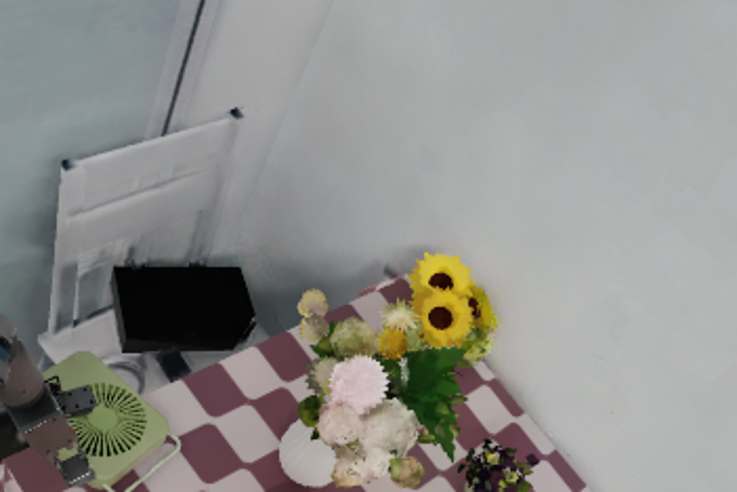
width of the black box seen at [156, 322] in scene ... 0.18 m
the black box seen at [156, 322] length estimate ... 0.26 m
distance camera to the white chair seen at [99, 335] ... 1.62 m
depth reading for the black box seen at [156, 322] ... 1.61 m
